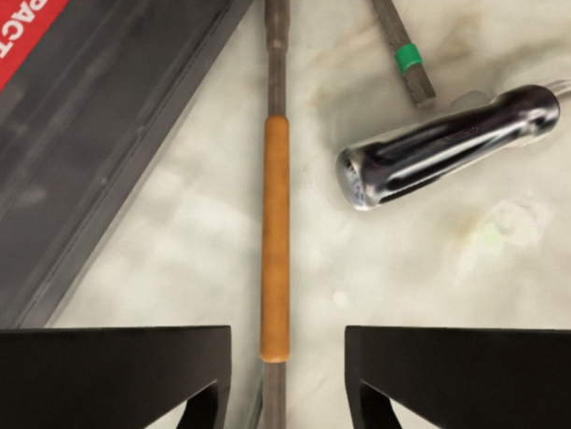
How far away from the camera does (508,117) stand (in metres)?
0.12

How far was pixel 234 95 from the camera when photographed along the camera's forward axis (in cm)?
14.5

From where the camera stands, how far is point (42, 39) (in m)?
0.10

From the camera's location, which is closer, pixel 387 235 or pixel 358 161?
pixel 358 161

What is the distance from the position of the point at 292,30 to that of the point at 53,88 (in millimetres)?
110

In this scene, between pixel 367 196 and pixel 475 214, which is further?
pixel 475 214

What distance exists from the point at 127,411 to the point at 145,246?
111mm

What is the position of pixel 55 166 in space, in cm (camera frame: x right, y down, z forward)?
(-7.0, -1.5, 9.1)

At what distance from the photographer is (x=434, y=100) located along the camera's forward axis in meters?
0.14

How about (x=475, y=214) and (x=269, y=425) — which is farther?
(x=475, y=214)

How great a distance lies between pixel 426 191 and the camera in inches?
5.30

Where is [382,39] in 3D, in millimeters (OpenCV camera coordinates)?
(48, -87, 151)

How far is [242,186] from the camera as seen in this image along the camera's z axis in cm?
13.5

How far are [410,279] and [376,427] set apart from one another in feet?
0.27

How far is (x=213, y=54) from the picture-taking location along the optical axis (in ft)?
0.46

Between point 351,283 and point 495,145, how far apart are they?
3.08 inches

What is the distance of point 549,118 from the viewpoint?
0.12 m
